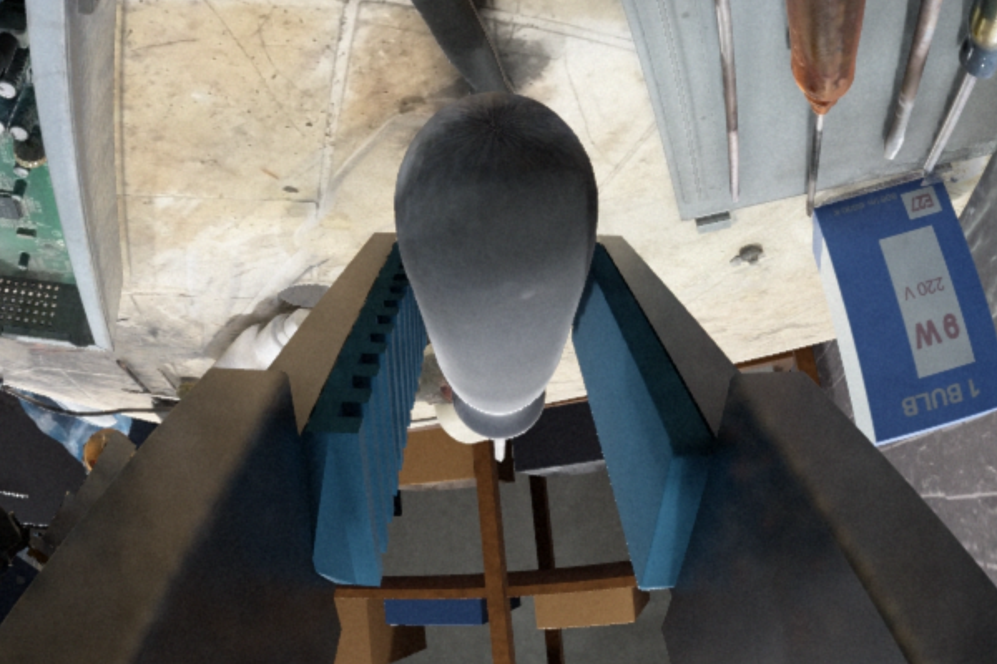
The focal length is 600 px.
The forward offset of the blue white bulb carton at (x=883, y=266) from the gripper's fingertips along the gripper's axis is 0.16 metres.
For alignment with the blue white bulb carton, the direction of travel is right.
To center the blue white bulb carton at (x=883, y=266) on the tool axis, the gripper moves 0.20 metres right and 0.05 metres down.
